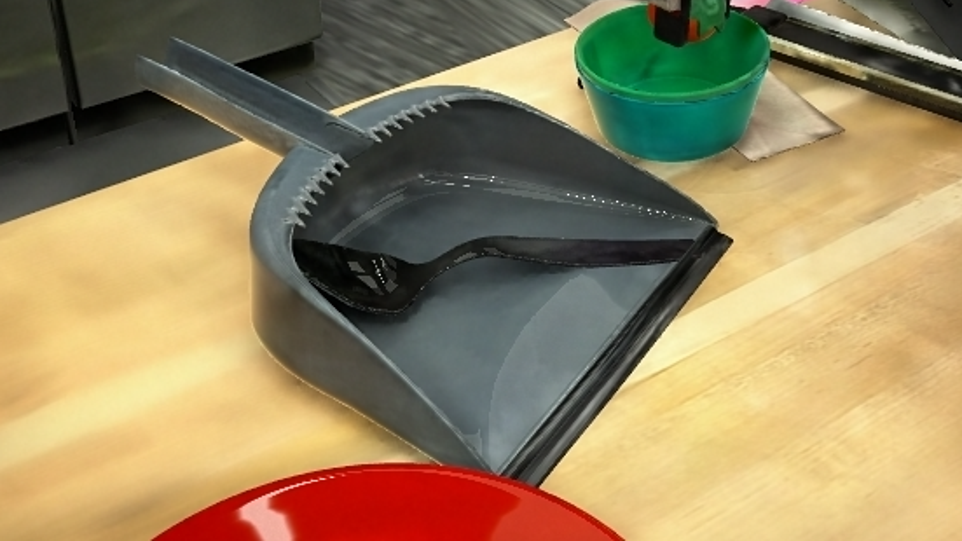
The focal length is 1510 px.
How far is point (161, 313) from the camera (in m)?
0.80
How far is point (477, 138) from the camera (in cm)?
88.2
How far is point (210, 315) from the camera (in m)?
0.80
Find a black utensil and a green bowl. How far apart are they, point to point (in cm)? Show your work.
Black utensil: pixel (339, 278), depth ≈ 79.3 cm
Green bowl: pixel (674, 102), depth ≈ 87.9 cm
Offset in the image plane ≈ 20.5 cm
Depth offset = 87.9 - 79.3 = 8.6 cm
Straight-line distance = √(offset in the image plane² + depth offset²) = √(20.5² + 8.6²) = 22.2 cm
